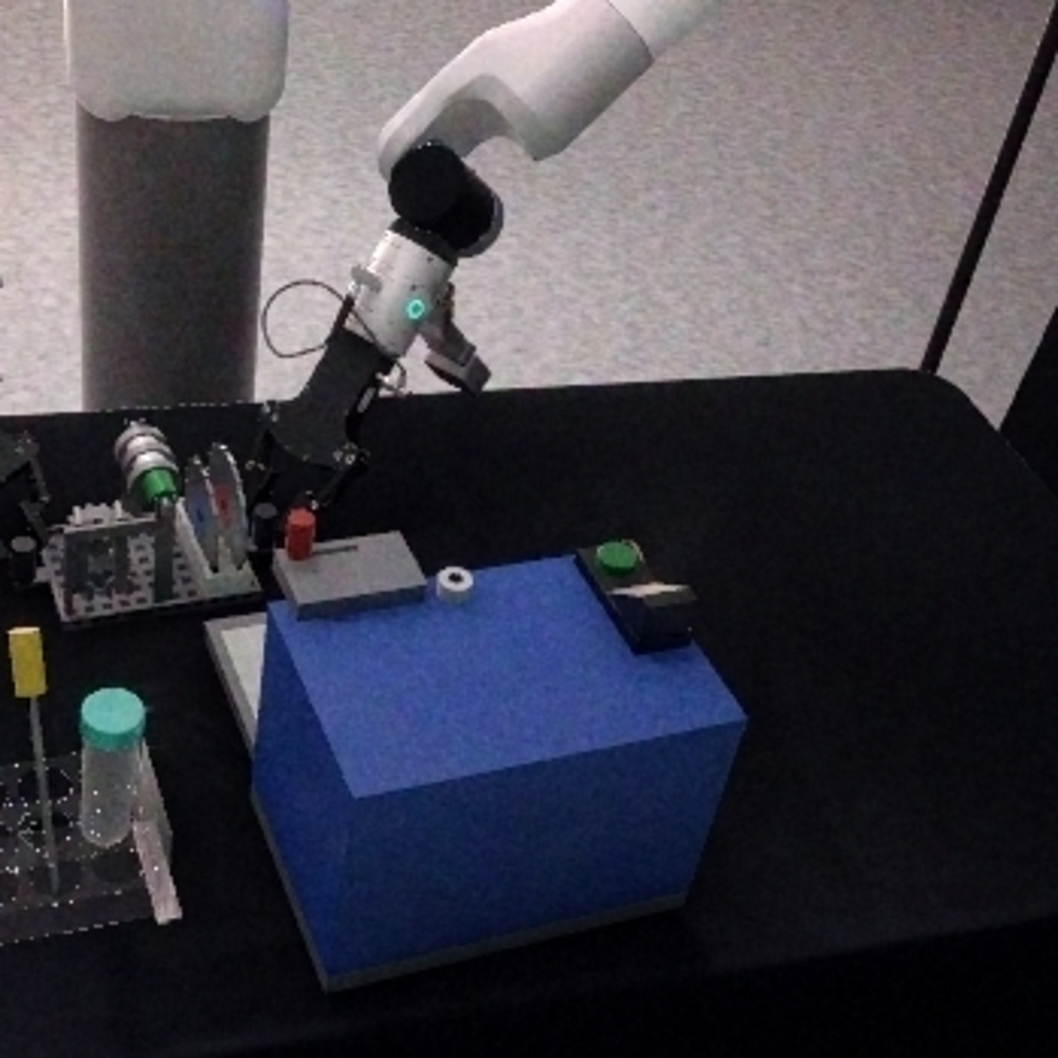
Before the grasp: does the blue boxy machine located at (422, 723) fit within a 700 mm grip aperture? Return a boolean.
True

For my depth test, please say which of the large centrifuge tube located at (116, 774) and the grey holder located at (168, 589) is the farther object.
The grey holder

